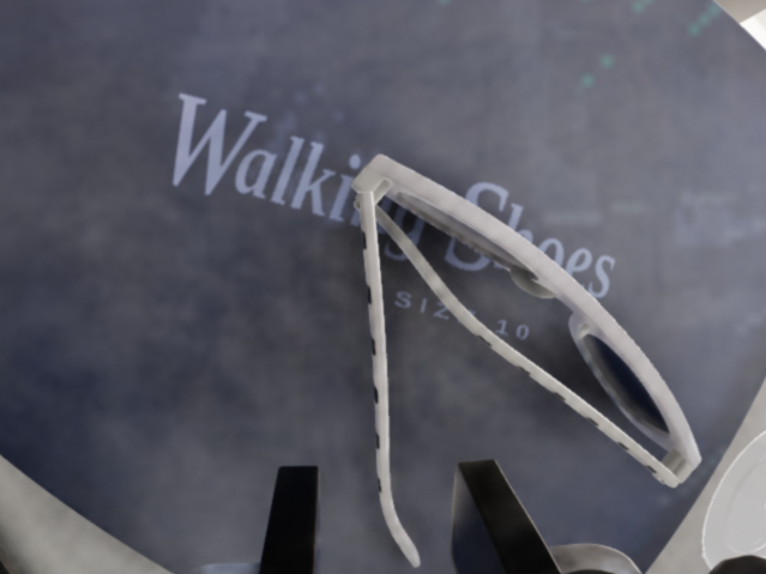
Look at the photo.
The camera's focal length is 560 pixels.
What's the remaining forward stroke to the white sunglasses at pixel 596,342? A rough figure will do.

5 cm

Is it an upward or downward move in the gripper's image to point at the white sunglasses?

Up

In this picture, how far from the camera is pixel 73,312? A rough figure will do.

16 cm

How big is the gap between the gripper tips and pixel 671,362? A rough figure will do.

12 cm

